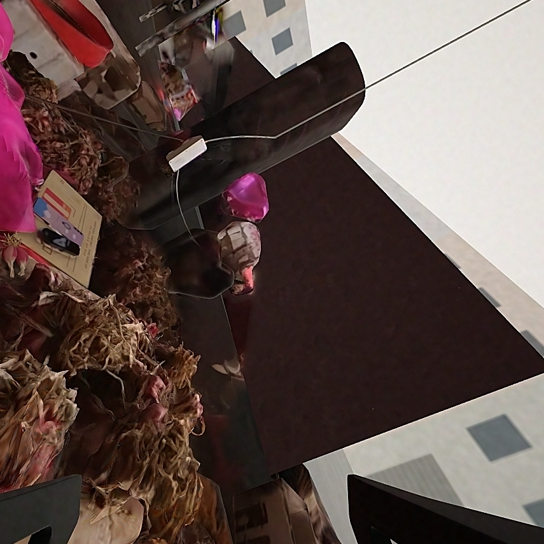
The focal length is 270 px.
How far do you have to raise or lower the gripper, in its own frame, to point straight at the spot at pixel (27, 541) in cm? Answer: 21.3 centimeters down
Which way is the spot at pixel (14, 431) from the fingertips, left or right, and how far in cm? Answer: 21.1 centimeters to the left
how much left or right till im lined up with the spot at pixel (27, 541)
Answer in cm. Answer: 23.8 centimeters to the left
How far forward until the jaws are level with the spot at pixel (14, 431) in cm? Answer: 18.7 centimeters
